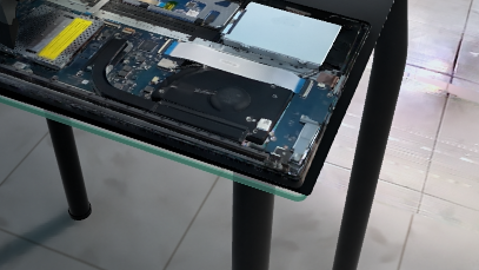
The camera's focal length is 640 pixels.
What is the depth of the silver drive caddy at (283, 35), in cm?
67.7
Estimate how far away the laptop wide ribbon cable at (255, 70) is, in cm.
64.9
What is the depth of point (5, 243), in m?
1.359
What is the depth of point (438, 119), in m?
1.691
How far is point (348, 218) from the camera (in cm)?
105.9
